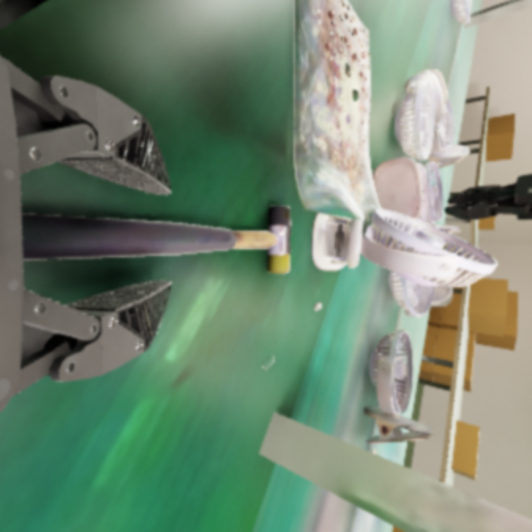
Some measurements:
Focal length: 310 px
forward gap from the jaw tips along the gripper's pointing direction to point (295, 212): 16.5cm.
required vertical end effector shift to point (237, 493), wrist frame: Down 24.1cm.
L/R of point (295, 212) w.r.t. gripper: Right.
point (237, 493) distance along gripper axis: 8.5cm.
sideways offset of point (237, 493) from fingertips: Right 2.4cm.
